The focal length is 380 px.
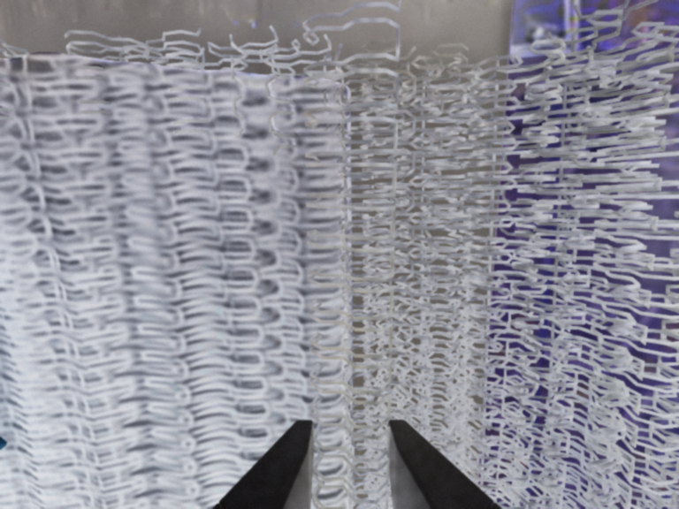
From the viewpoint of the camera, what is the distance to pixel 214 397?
0.394 ft

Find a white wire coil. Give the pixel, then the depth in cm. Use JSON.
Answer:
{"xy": [339, 63], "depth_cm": 7.3}

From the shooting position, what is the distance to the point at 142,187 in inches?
4.16

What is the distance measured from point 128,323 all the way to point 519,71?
0.12 m

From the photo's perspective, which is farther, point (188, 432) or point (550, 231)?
point (188, 432)

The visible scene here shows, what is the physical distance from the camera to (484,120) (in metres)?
0.10

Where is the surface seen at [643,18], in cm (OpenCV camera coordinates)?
(6.9, -5.4, 8.8)

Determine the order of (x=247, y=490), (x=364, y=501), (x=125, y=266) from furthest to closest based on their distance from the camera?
(x=125, y=266)
(x=364, y=501)
(x=247, y=490)

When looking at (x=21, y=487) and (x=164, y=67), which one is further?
(x=21, y=487)

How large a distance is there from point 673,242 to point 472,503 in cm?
8.1

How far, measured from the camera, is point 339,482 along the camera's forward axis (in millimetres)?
124

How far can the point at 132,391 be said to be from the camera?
0.384ft

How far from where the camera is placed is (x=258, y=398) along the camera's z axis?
0.12 meters

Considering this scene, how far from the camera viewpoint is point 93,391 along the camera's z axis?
113mm

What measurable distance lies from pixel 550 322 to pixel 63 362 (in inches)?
5.57

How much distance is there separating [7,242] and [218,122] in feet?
0.22

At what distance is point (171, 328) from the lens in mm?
113

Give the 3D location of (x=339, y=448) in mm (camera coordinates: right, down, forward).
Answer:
(0, 45, 89)
